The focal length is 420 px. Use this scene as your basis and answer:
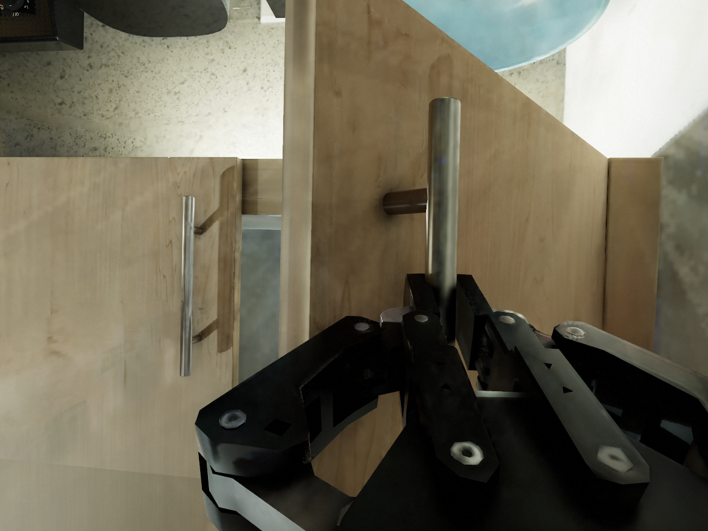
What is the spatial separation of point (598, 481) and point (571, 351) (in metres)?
0.054

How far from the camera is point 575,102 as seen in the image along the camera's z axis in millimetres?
667

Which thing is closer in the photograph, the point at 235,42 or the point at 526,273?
the point at 526,273

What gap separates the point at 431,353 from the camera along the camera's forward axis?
0.100 m

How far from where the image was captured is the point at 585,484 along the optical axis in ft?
0.229

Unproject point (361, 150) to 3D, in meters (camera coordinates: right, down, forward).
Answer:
(0.003, -0.045, 0.164)

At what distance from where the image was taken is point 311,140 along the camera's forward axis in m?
0.148

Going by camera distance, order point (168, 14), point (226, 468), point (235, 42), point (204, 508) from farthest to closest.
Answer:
1. point (235, 42)
2. point (168, 14)
3. point (204, 508)
4. point (226, 468)

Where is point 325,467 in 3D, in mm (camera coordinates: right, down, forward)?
(-11, 76, 155)

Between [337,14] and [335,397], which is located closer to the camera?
[335,397]

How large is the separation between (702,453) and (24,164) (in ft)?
2.221

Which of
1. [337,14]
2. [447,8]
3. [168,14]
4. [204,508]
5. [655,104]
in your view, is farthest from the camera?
[168,14]

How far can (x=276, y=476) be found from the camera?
0.080 m

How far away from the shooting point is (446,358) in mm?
98

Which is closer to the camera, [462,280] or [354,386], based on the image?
[354,386]

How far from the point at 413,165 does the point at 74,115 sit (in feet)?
3.005

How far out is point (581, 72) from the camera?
644mm

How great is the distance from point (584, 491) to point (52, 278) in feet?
2.017

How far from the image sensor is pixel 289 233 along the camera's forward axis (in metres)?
0.156

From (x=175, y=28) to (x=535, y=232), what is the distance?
750 millimetres

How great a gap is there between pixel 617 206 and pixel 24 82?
108.3 cm

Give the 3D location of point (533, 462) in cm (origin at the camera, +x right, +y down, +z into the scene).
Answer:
(3.4, 3.7, 7.8)

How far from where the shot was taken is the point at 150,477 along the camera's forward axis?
0.510 metres
